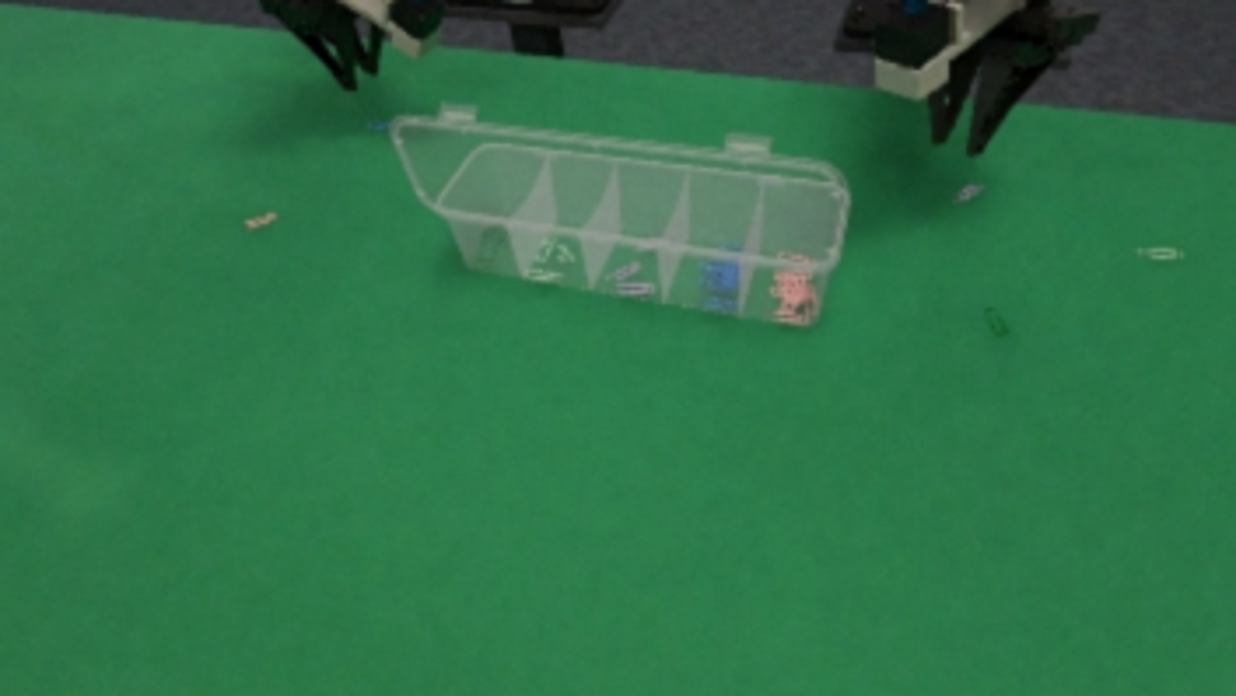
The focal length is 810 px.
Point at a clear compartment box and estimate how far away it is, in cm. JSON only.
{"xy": [782, 253], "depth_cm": 48.1}
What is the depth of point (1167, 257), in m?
0.553
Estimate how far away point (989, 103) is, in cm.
50.5
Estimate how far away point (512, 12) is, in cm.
92.5
